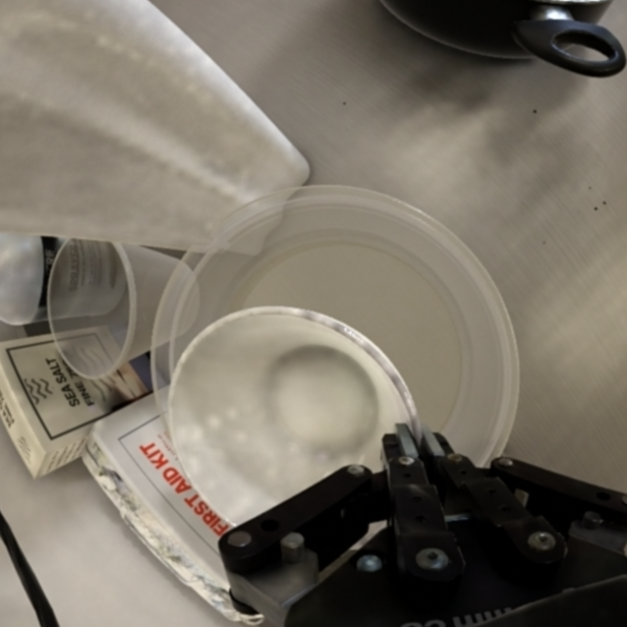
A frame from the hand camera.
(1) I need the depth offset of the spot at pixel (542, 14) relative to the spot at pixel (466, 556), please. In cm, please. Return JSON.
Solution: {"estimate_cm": 7.9}
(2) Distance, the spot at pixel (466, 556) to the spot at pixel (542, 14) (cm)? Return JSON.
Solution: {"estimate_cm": 30.1}
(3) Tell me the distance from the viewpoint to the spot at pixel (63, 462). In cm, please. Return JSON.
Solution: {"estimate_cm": 22.1}
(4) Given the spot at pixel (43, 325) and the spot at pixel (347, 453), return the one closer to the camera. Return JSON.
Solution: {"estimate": "spot at pixel (347, 453)"}
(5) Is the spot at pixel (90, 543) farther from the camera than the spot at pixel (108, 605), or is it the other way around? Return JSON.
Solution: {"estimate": "spot at pixel (90, 543)"}
